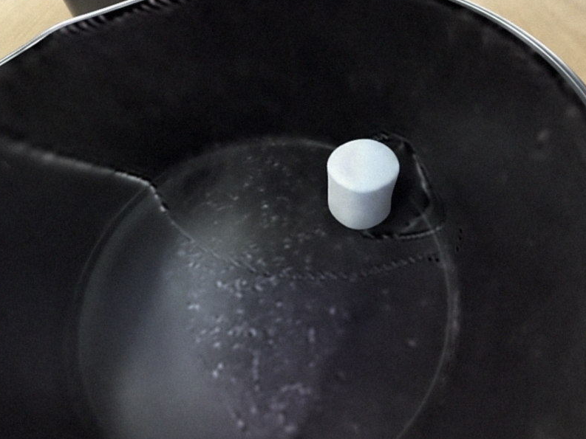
Let me know the depth of the small white cylinder near (x=357, y=198). Report lengths in millimetres.

Somewhere near 122 mm.

Let me know the depth of the spot at (x=238, y=53). Report lengths in millimetres.

Somewhere near 139 mm.

Let me know the depth of the spot at (x=129, y=351). Report lengths in millimetres.

Somewhere near 122 mm.

Let me know the depth of the spot at (x=357, y=392). Report lengths in millimetres.

Somewhere near 108 mm.

Let me know the depth of the spot at (x=530, y=301). Report lengths in millimetres.

Somewhere near 72 mm.

Let me know the depth of the spot at (x=153, y=81). Report lengths in millimetres.

Somewhere near 138 mm.

how far is the small white cylinder near (x=357, y=198) from the spot at (x=357, y=392) in real life
Report lengths in millimetres.

Looks like 66 mm.

camera to the spot at (x=111, y=273) distance pls
Report lengths in millimetres.

Depth: 142 mm.

